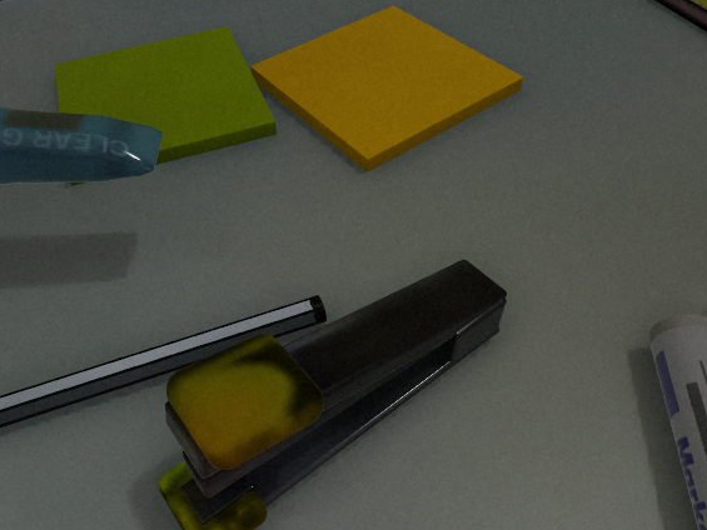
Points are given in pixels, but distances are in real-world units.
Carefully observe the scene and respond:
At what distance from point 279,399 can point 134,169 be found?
3.01 inches

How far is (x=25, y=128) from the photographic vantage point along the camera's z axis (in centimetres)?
14.6

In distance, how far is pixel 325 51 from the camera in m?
0.246

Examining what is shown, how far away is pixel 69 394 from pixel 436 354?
9.2 cm

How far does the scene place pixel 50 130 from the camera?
5.78 inches

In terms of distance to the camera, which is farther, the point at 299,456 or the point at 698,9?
the point at 698,9

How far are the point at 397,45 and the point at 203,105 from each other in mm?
83

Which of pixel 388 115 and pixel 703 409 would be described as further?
pixel 388 115

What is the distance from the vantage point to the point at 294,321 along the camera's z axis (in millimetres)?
159

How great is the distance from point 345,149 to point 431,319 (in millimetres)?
91

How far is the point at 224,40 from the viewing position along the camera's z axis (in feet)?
0.833

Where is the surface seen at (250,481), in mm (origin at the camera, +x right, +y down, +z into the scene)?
(-23, 48, 132)

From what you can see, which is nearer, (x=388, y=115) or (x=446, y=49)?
(x=388, y=115)

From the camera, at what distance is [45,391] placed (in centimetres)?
14.4

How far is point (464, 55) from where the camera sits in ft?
0.795

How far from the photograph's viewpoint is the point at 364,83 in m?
0.231

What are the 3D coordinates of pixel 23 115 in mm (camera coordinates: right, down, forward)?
(-84, -38, 149)
